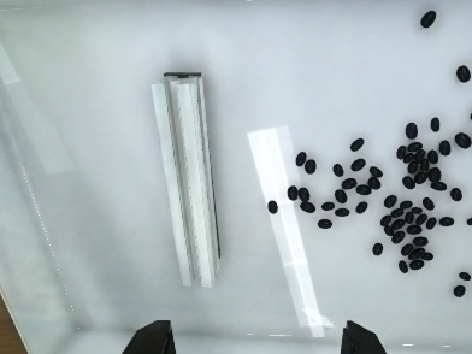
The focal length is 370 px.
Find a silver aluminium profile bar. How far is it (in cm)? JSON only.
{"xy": [184, 110], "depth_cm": 17.6}
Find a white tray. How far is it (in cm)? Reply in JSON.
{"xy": [272, 51], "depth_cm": 18.5}
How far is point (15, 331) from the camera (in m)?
0.30
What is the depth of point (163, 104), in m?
0.18
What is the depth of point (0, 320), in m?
0.30
